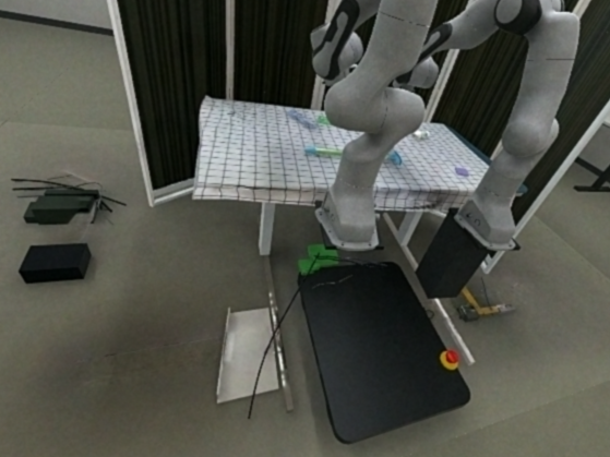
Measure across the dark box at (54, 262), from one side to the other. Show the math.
True size ≈ 16.5 cm
Edge pixels: (53, 244), (56, 281)
Size in the image = √((56 − 53)² + (281 − 244)²) = 37 px
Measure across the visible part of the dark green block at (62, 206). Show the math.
True size ≈ 17.9 cm
Edge pixels: (62, 189), (62, 224)
Size in the image = 224 − 189 = 35 px
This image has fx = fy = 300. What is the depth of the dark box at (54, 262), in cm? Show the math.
Depth = focal length × true size / size in the image = 300 × 16.5 / 37 = 133.8 cm
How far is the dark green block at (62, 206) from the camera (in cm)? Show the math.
Depth = focal length × true size / size in the image = 300 × 17.9 / 35 = 153.4 cm
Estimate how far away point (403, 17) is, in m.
0.573
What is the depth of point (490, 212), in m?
0.973
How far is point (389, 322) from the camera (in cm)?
134.2
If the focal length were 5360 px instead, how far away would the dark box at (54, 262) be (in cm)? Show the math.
Depth = focal length × true size / size in the image = 5360 × 16.5 / 37 = 2390.3 cm
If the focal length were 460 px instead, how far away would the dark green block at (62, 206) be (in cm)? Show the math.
Depth = focal length × true size / size in the image = 460 × 17.9 / 35 = 235.3 cm
